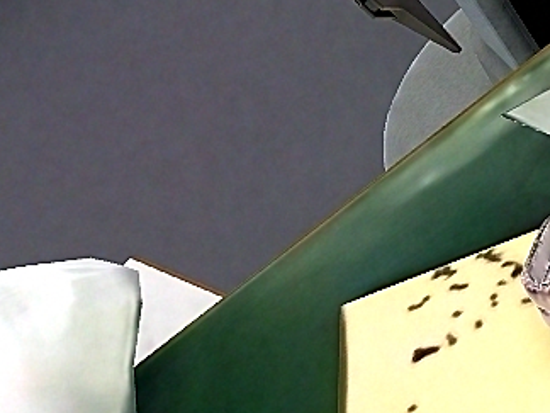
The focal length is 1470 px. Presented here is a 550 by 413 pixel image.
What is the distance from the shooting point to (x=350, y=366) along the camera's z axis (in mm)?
649

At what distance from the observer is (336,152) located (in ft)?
6.880

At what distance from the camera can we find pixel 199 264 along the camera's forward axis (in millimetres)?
2113

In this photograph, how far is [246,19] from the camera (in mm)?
2505

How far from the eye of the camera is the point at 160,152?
7.815ft

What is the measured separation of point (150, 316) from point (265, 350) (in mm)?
379

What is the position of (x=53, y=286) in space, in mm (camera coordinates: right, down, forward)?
(-111, 40, 741)

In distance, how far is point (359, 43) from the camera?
7.385ft

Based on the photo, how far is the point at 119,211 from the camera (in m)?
2.334

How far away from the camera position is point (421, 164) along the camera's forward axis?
71.7 cm

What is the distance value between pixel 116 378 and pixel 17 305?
0.070 metres

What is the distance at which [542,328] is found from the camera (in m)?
0.597

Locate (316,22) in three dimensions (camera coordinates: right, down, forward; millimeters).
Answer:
(67, -297, 2364)

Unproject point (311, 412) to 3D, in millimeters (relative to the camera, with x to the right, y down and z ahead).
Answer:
(16, 90, 649)
